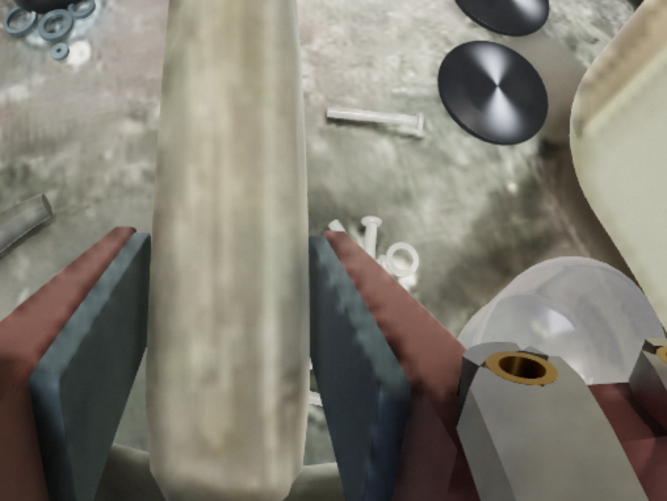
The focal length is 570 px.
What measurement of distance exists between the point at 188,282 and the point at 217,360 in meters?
0.014

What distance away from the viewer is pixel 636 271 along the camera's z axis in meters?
0.184

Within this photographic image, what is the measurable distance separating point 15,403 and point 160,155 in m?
0.067

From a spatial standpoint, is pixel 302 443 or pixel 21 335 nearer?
pixel 21 335

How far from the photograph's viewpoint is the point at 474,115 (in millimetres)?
210

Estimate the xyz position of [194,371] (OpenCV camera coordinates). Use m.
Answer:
(-0.021, 0.019, 0.085)

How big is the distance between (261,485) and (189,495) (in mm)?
11

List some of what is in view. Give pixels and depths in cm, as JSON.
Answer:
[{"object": "black round cap", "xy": [477, 91], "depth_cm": 21.2}]

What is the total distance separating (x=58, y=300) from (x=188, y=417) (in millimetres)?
31

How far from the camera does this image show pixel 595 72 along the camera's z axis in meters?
0.166

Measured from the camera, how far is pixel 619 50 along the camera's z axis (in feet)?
0.491

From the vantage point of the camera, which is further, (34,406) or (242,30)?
(242,30)

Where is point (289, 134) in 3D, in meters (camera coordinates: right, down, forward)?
(-0.008, -0.021, 0.104)

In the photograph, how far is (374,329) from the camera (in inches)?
2.54

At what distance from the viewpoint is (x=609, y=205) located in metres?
0.178

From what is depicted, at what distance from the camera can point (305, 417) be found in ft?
0.316

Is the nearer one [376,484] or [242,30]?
[376,484]

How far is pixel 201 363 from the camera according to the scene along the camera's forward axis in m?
0.085
